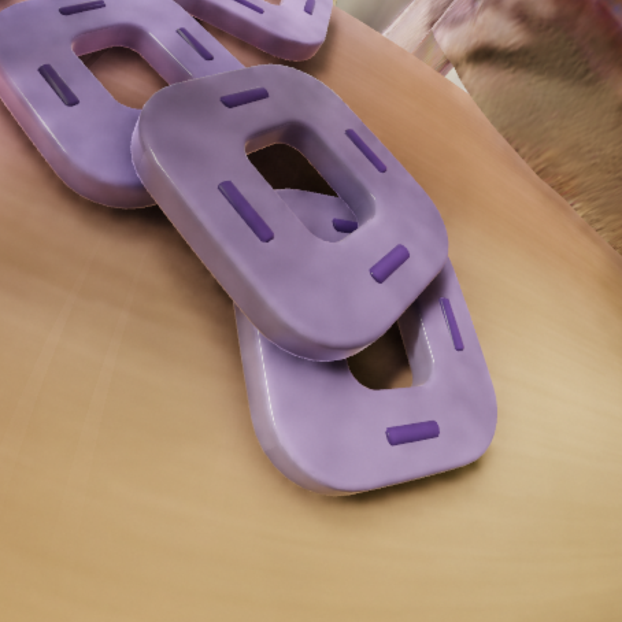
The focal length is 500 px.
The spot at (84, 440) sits five centimetres from the camera.
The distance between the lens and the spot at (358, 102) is eleven centimetres.
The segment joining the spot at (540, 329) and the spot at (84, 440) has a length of ten centimetres.
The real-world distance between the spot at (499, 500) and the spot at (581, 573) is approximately three centimetres.
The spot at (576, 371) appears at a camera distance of eleven centimetres.
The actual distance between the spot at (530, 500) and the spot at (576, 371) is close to four centimetres.
